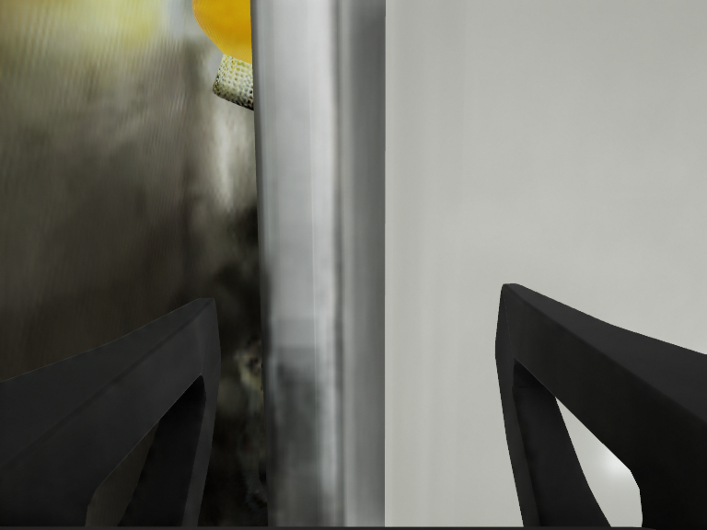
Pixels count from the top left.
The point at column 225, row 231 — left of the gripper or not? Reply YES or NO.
YES.
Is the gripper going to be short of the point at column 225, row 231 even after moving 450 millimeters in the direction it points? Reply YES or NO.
NO.
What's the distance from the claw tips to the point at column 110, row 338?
0.120 meters.
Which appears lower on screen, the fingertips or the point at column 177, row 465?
The point at column 177, row 465.
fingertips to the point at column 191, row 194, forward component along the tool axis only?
0.181 meters.
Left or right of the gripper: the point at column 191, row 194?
Left.
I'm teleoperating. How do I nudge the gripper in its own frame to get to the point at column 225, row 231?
Left: 0.056 meters; down: 0.078 meters; forward: 0.189 meters.
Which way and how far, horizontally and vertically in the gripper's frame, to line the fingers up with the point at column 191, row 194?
Left: 0.067 meters; down: 0.057 meters.
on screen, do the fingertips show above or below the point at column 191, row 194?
Below.
